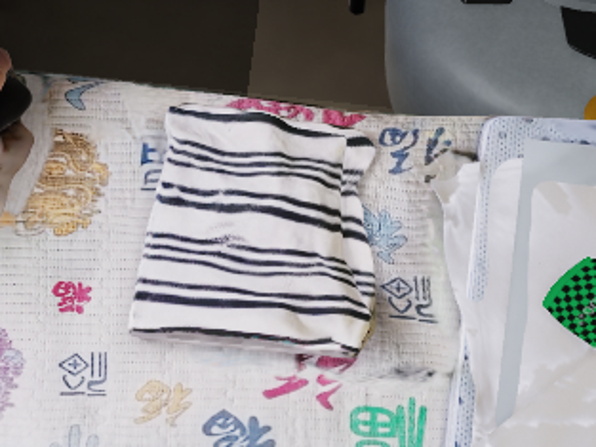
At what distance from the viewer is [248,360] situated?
4.247m

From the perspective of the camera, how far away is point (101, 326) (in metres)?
4.264

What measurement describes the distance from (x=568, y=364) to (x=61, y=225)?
56.4 cm

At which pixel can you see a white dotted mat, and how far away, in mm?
[562,130], 4459 mm

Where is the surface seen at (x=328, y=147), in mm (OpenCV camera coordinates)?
(33, -83, 4412)

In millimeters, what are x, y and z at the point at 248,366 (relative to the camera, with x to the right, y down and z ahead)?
(-52, 150, 4242)

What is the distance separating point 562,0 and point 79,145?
2.289 feet

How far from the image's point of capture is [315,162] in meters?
4.391

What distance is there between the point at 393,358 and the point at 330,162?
0.846 feet

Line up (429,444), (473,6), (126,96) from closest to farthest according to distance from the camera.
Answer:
1. (429,444)
2. (126,96)
3. (473,6)

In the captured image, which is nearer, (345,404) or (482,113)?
(345,404)

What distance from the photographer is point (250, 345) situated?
4.244m

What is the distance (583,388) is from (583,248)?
18.9cm

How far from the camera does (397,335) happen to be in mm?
4279

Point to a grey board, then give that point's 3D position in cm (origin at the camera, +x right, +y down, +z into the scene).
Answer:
(570, 168), at (29.7, -6.0, 441.6)

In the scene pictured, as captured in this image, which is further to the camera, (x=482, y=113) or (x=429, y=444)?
(x=482, y=113)

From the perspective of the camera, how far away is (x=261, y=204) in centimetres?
434.0

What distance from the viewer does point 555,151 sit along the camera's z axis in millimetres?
4429

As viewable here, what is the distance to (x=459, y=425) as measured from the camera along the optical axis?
4.204 metres
